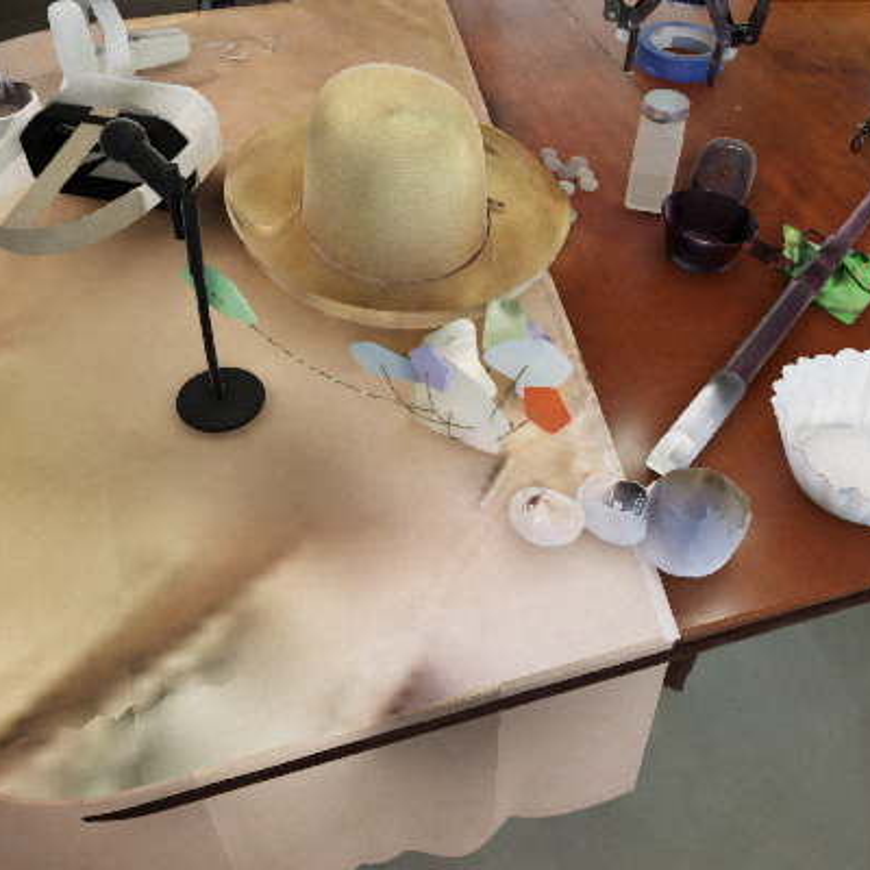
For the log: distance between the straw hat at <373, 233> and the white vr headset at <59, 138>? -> ~0.361 metres
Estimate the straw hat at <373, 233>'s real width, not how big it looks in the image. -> ~0.211 metres
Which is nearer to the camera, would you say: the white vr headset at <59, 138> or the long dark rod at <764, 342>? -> the long dark rod
